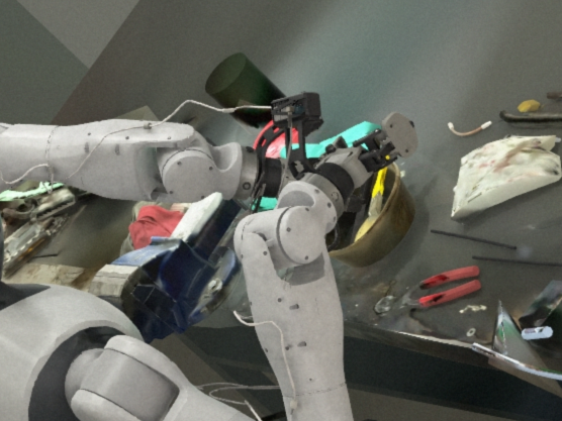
If I drew a straight line from the spot at pixel [372, 153] to the blue bench vise at [213, 275], how long would it be? Tell me briefly.
Around 0.75m, point to point.
distance camera the blue bench vise at [213, 275]
Tell me briefly.
Roughly 3.82m.
Is it more than 2m from the camera to the stained cream rag at [525, 171]?
Yes.
Please tell me the depth of the red handled cutter at [383, 304] as seen from the camera. Tell me briefly.
Roughly 3.46m from the viewpoint.
What's the distance to the spot at pixel [372, 153] from the camera position? Tell me briefly.
Estimated at 3.13m.
Tell me how far into the scene the spot at pixel [384, 243] sits, measured from the camera. Tell me briefly.
Around 3.53m.
i need the depth for the spot at pixel [4, 321]
Tell me briefly.
Depth: 3.25m.
